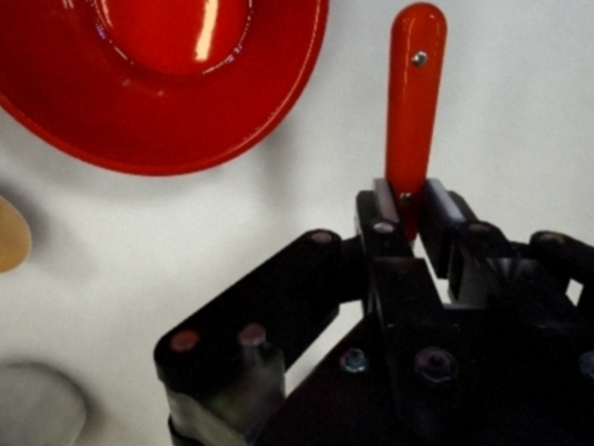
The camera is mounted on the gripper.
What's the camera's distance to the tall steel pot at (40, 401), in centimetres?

Maybe 32.5 centimetres.

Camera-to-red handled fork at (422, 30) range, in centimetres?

It's about 12.7 centimetres away.

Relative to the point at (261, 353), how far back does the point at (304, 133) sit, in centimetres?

The point at (304, 133) is 16.1 centimetres farther back.

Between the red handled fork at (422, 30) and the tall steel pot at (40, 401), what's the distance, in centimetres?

Straight line: 35.5 centimetres.

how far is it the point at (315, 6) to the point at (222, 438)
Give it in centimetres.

Roughly 15.3 centimetres.

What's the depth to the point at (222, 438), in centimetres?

Its depth is about 8.0 centimetres.

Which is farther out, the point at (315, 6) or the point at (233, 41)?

The point at (233, 41) is the farther one.

